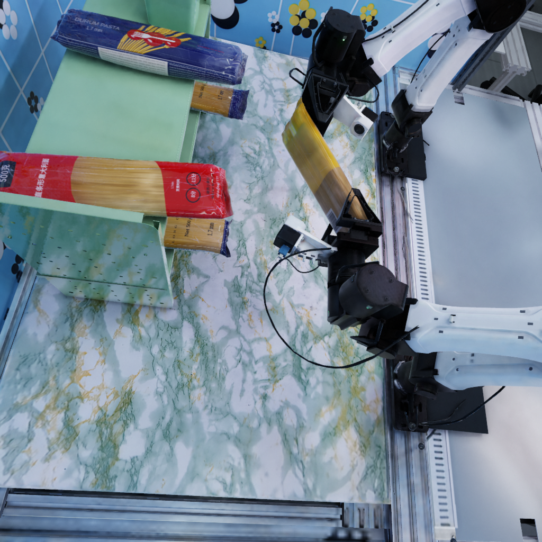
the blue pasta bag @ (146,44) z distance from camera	0.536 m
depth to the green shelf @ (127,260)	0.493 m
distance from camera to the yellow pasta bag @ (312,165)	0.616 m
